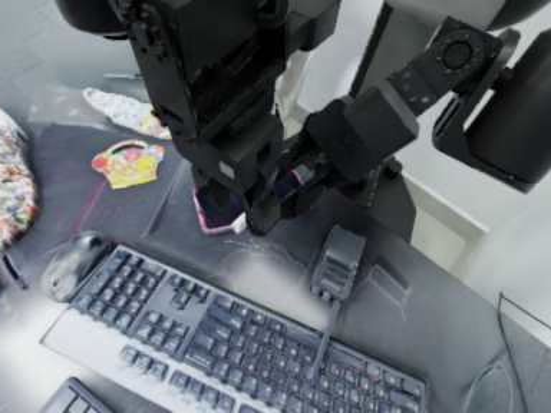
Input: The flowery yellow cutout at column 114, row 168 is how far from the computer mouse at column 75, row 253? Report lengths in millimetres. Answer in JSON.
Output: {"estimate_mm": 162}
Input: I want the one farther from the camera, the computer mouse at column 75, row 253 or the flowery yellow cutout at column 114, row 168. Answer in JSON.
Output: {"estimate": "flowery yellow cutout"}
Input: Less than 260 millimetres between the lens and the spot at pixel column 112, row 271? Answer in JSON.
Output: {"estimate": false}
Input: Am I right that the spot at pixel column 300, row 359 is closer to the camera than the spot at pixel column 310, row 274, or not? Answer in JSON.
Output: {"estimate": true}
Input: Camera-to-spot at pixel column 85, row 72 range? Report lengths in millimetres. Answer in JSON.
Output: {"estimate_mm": 647}
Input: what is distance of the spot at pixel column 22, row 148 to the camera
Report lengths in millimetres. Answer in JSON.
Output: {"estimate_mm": 540}
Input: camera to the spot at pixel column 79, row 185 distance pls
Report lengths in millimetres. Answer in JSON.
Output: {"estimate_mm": 533}
